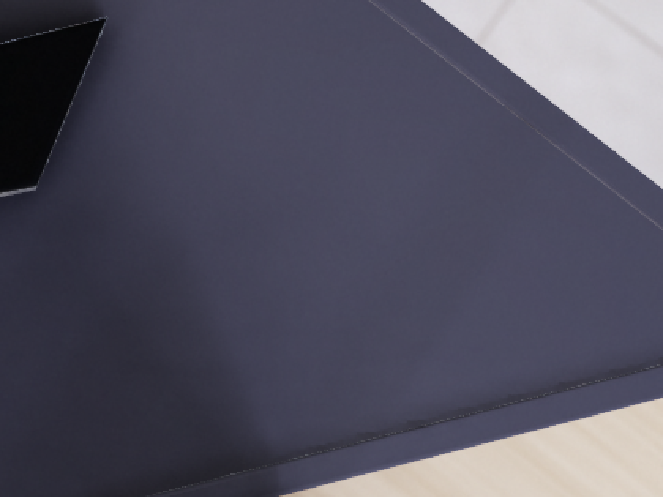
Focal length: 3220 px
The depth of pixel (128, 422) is 1.55 meters.
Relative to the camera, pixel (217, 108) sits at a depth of 1.57 meters.
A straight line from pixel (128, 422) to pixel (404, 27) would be 0.24 meters long.
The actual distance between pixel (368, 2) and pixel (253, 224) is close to 0.12 meters.
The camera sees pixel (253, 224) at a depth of 1.56 meters.
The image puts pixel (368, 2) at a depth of 1.58 meters.
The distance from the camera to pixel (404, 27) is 1.58 meters.
